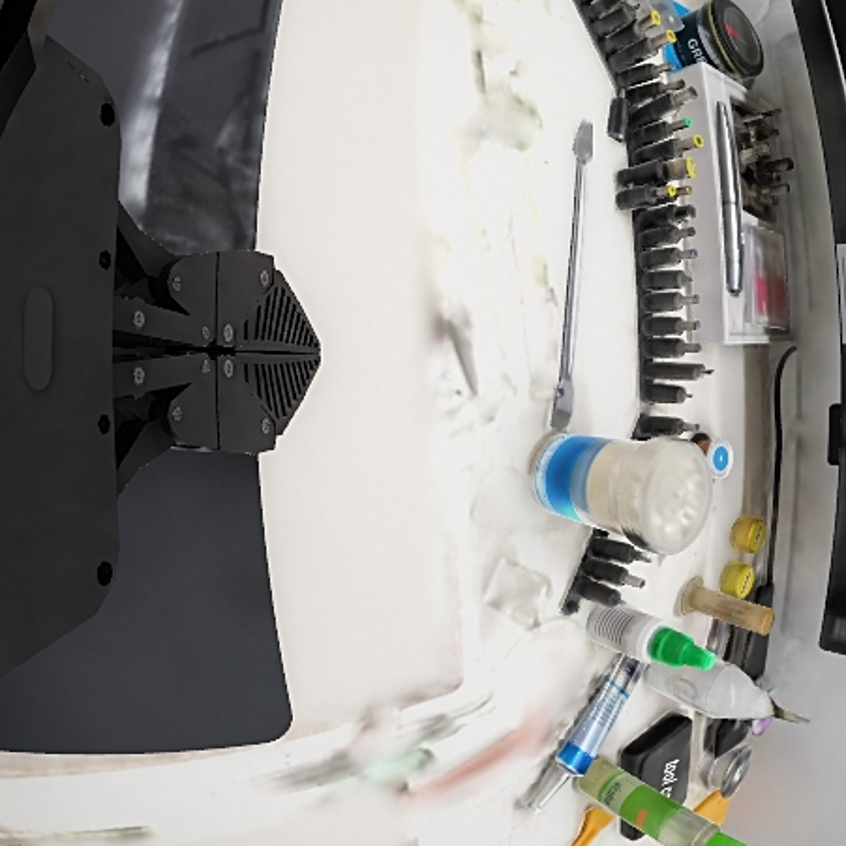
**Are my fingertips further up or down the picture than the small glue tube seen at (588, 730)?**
up

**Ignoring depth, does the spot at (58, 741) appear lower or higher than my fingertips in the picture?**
lower

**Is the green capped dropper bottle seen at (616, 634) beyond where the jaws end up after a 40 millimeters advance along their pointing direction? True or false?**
true

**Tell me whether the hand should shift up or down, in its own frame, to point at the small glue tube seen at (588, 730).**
down

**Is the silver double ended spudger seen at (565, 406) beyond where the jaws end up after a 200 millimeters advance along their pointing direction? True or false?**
false

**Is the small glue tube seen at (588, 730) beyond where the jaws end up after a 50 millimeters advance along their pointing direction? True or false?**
true

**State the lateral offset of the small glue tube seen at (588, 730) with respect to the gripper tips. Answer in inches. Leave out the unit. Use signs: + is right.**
5.2

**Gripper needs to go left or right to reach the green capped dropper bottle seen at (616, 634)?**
right

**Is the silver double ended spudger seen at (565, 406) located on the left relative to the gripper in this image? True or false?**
false

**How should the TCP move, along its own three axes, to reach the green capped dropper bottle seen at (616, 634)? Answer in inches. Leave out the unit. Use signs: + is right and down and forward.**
[5.6, 6.2, 3.5]

